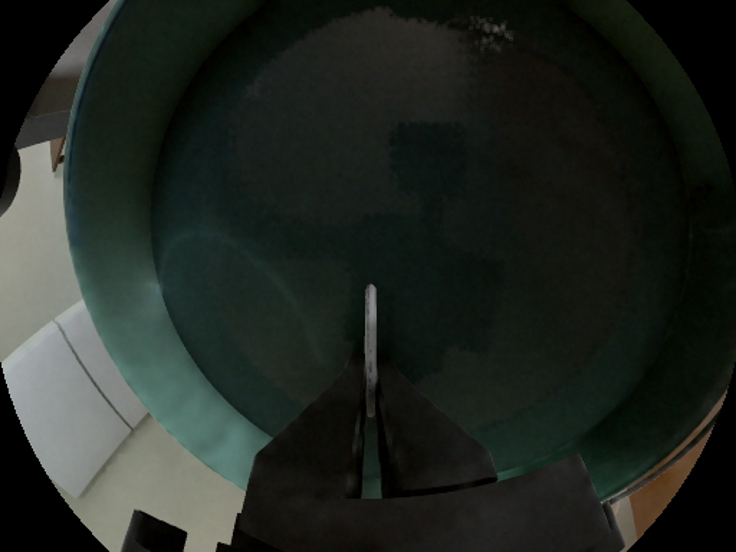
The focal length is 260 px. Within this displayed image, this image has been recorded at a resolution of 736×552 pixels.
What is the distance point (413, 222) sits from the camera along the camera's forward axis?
0.236 feet

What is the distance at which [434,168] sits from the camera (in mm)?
65

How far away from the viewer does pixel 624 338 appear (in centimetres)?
6.8

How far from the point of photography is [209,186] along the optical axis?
0.081 m

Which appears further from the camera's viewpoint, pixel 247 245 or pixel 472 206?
pixel 247 245

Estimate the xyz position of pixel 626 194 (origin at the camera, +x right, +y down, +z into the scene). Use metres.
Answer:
(0.082, -0.026, 0.051)

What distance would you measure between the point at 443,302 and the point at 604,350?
3.04 inches

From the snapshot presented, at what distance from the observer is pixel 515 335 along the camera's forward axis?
0.080 m

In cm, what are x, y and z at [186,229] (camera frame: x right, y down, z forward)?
(-7.8, -2.0, 9.2)

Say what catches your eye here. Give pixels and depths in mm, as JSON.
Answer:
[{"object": "thin grey disc", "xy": [371, 407], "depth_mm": 88}]

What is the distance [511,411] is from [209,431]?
0.172 m

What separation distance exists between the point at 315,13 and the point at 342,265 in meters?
0.083

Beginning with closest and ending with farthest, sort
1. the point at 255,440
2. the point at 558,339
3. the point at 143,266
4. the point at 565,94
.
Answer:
1. the point at 565,94
2. the point at 558,339
3. the point at 143,266
4. the point at 255,440

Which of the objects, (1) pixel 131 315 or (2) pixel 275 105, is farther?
(1) pixel 131 315

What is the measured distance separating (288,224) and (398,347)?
0.057m

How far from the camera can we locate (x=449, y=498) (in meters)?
0.032

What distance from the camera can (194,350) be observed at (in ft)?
0.417

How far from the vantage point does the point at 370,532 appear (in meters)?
0.028
